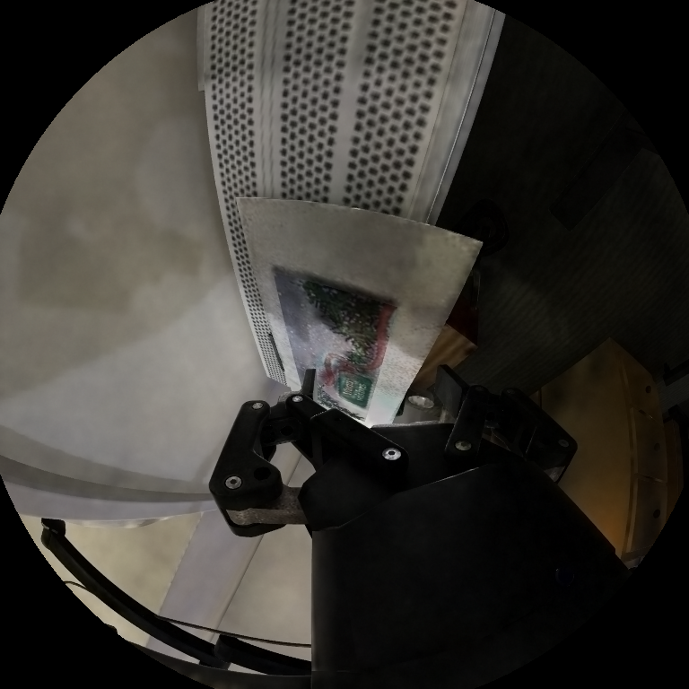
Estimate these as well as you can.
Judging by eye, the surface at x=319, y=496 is 6.5 cm from the camera.
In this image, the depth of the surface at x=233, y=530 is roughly 6.6 cm.
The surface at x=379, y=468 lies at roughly 7.1 cm from the camera.
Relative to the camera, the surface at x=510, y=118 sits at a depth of 29.4 cm.
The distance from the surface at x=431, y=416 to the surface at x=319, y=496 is 155.8 cm.
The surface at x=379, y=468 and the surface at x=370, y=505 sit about 1.3 cm from each other.
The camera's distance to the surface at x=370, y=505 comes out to 6.2 cm.
